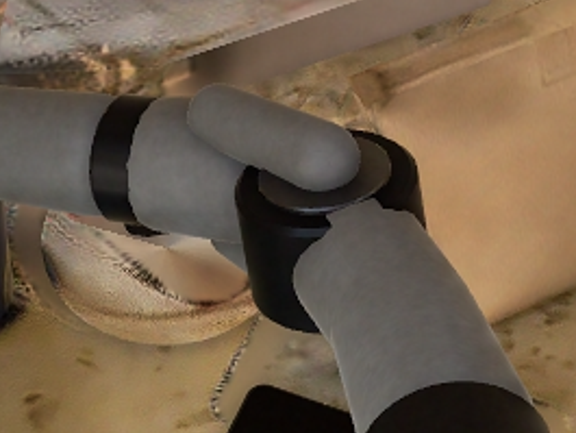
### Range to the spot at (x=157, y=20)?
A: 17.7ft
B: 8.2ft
B

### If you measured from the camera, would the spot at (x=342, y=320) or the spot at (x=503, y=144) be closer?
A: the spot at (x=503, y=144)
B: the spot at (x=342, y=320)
B

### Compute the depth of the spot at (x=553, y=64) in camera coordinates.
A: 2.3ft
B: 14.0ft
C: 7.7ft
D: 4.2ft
C

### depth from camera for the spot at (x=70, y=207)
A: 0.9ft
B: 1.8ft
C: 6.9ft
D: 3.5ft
C

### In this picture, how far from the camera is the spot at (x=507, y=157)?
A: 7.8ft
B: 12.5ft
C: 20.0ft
A

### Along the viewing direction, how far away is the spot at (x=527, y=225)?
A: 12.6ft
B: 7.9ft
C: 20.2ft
B

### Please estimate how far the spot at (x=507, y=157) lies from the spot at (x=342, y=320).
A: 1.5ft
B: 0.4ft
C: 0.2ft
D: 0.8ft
A

